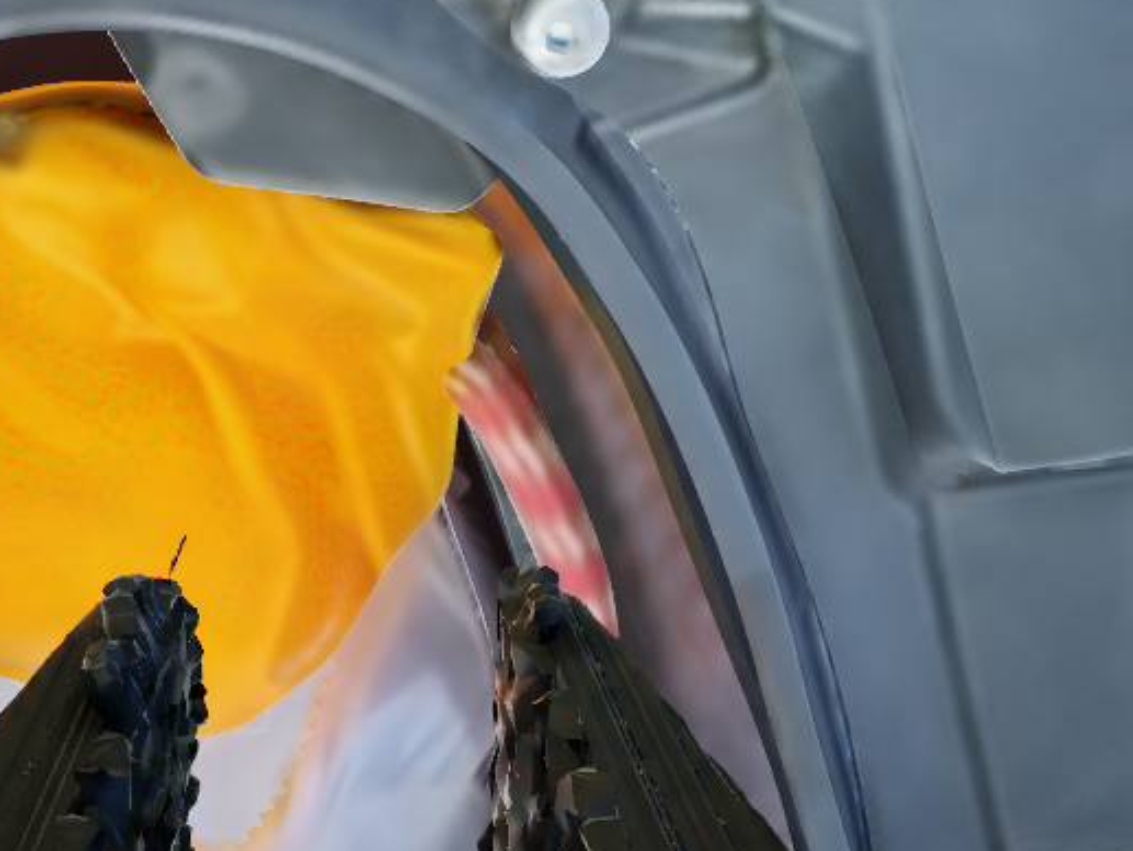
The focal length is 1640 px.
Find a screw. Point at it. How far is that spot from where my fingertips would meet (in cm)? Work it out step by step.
Where the fingertips would meet: pixel (341, 659), depth ≈ 9.9 cm
Screw: pixel (566, 47), depth ≈ 18.6 cm
Ahead = object depth - fingertip depth = 18.6 - 9.9 = 8.7 cm
Right of the fingertips ≈ 2.1 cm
Down from the fingertips ≈ -5.2 cm
Total distance = sqrt(ahead^2 + right^2 + down^2) = sqrt(8.7^2 + 2.1^2 + (-5.2)^2) = 10.4 cm
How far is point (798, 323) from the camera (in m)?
0.22
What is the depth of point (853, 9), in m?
0.18
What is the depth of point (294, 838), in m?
0.26
